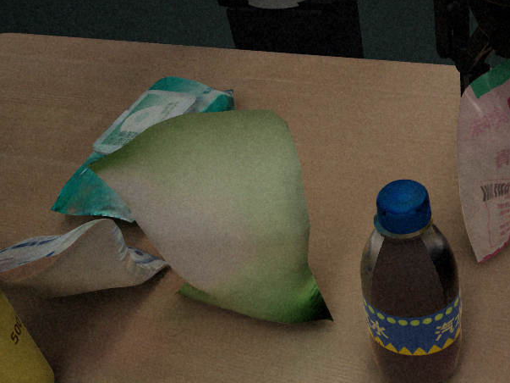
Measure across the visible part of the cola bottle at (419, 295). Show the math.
True span ≈ 6.1 cm
Opposite edges: (362, 301), (460, 292)
Span in the image = √((460 - 362)² + (301 - 292)²) = 98 px
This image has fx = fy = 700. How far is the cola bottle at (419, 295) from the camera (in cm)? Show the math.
Depth = focal length · true span / span in the image = 700 · 6.1 / 98 = 43.6 cm
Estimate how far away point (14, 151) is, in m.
0.775
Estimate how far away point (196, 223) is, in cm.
47.0
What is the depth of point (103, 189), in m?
0.636
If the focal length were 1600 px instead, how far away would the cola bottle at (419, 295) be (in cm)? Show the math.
Depth = focal length · true span / span in the image = 1600 · 6.1 / 98 = 99.6 cm
